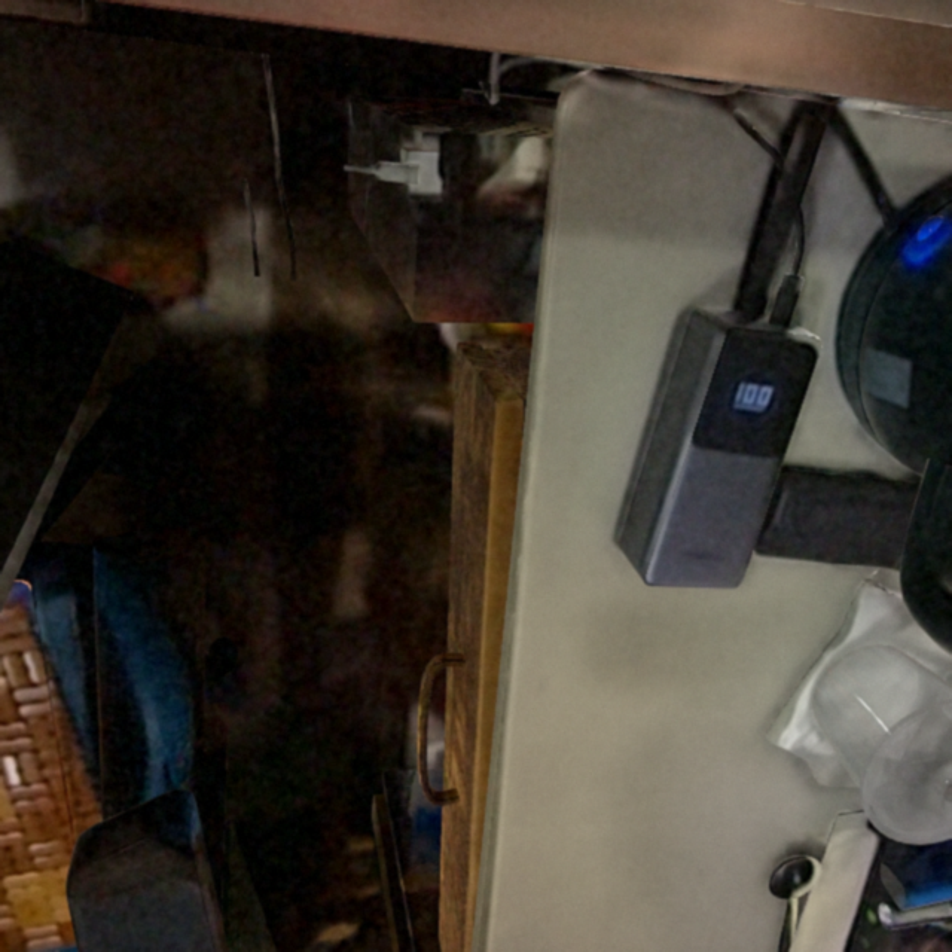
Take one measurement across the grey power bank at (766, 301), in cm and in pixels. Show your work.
Physical span ≈ 22.0 cm
Endpoints: (670, 587), (826, 123)
Span in the image = √((826 - 670)² + (587 - 123)²) = 490 px
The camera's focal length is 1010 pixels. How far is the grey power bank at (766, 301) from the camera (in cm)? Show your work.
Distance = focal length × physical span / span in the image = 1010 × 22.0 / 490 = 45.3 cm
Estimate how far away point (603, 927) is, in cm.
63.5
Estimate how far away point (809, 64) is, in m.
0.276
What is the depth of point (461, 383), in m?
0.638
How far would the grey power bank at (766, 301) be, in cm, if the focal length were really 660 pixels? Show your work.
Distance = focal length × physical span / span in the image = 660 × 22.0 / 490 = 29.6 cm
